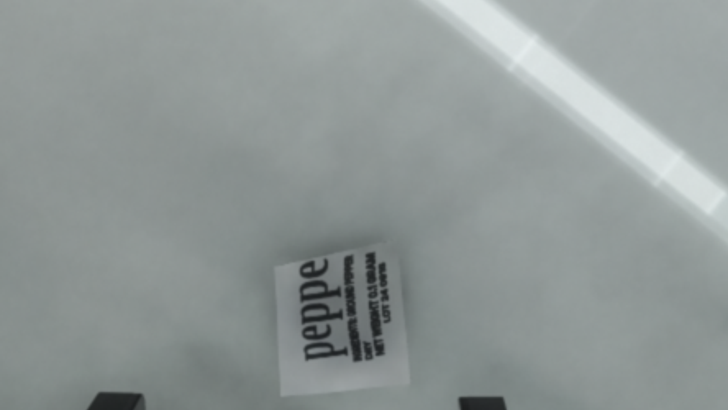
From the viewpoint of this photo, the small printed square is 177 mm away.
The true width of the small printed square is 25 mm.
